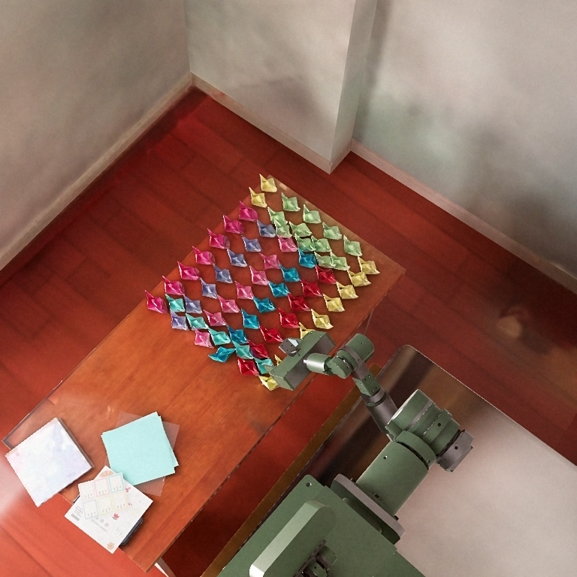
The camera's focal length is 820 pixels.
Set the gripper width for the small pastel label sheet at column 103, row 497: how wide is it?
About 0.11 metres
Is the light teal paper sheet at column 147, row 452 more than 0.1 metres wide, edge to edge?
Yep
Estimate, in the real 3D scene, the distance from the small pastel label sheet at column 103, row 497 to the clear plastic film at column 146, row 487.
About 0.11 metres
